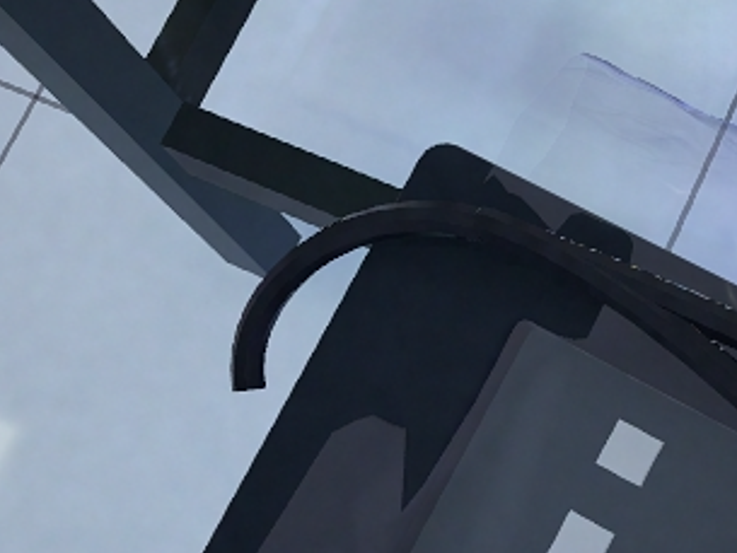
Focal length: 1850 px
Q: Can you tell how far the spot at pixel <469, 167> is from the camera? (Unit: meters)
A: 0.185 m
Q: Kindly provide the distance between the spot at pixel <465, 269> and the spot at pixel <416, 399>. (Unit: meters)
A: 0.014 m
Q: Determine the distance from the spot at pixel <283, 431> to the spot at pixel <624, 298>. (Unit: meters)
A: 0.038 m
